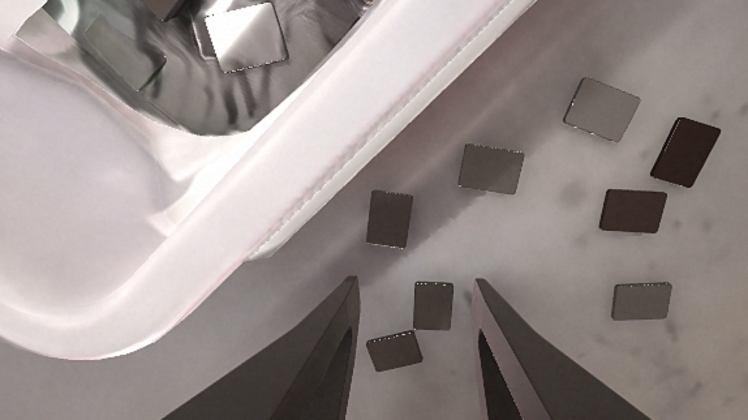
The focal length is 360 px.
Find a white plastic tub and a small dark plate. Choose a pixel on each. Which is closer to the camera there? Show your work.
White plastic tub: pixel (82, 217), depth ≈ 7.9 cm
Small dark plate: pixel (429, 304), depth ≈ 12.5 cm
Comparison: 7.9 < 12.5
Answer: white plastic tub
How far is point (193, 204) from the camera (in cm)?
9.3
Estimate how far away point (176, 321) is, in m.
0.06
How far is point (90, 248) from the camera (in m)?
0.08
